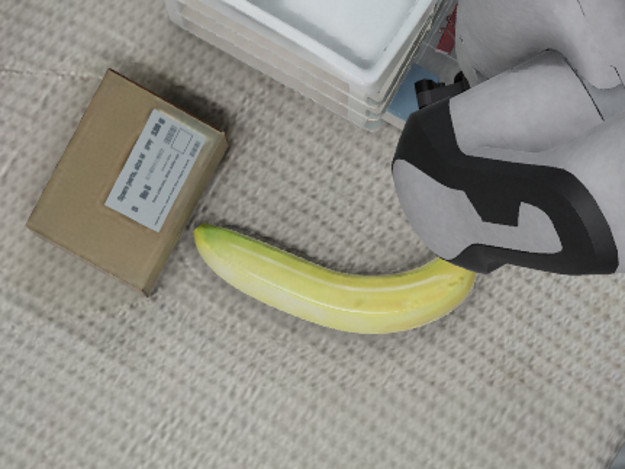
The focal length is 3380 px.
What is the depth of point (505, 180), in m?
1.776
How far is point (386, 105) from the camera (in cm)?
216.6
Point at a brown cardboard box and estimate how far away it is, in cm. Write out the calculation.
Location: (142, 148)
Edges: (85, 263), (170, 102)
Span in pixels = √((170 − 85)² + (263 − 102)²) = 182 px
Actual span ≈ 11.7 cm
Distance from the camera = focal length × actual span ÷ span in pixels = 3380 × 11.7 ÷ 182 = 217.3 cm
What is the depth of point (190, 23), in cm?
223.0
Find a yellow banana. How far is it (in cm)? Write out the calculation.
Location: (300, 279)
Edges: (208, 267), (459, 304)
Span in pixels = √((459 − 208)² + (304 − 267)²) = 254 px
Actual span ≈ 16.5 cm
Distance from the camera = focal length × actual span ÷ span in pixels = 3380 × 16.5 ÷ 254 = 219.6 cm
